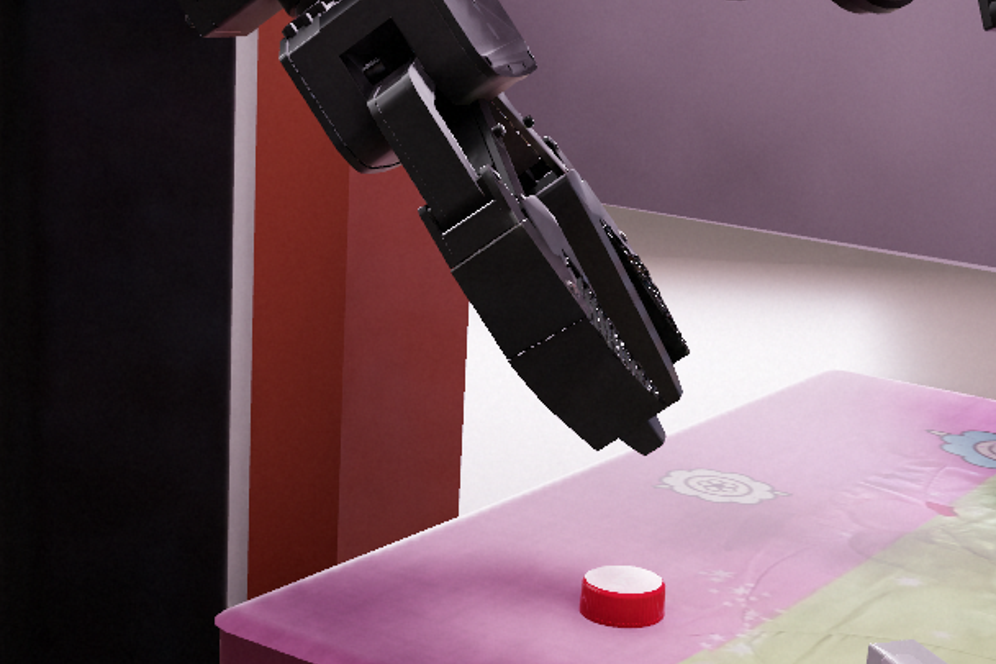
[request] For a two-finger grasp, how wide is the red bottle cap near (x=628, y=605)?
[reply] approximately 3.0 cm
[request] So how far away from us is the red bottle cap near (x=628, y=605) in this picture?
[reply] approximately 59.2 cm
